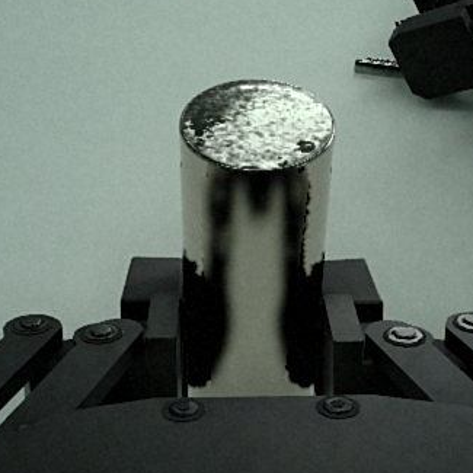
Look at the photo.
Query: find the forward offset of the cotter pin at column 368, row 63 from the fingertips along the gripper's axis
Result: 0.093 m
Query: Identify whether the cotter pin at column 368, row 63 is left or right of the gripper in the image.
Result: Right
